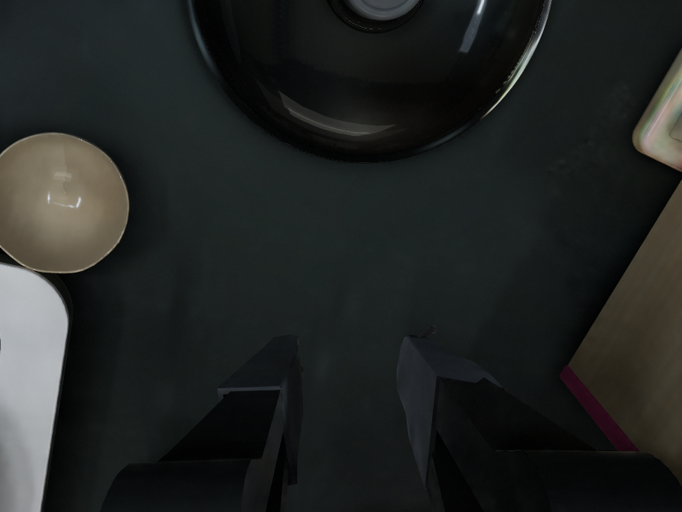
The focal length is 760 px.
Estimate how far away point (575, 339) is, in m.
0.301
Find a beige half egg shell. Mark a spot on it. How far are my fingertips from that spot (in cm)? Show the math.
Where the fingertips would meet: pixel (349, 353), depth ≈ 16.9 cm
Beige half egg shell: pixel (78, 184), depth ≈ 26.6 cm
Forward = object depth - fingertip depth = 26.6 - 16.9 = 9.7 cm
Right of the fingertips ≈ -8.9 cm
Down from the fingertips ≈ -5.1 cm
Distance = √(forward² + right² + down²) = √(9.7² + (-8.9)² + (-5.1)²) = 14.1 cm
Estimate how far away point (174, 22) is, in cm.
25.1
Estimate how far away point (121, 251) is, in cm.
27.8
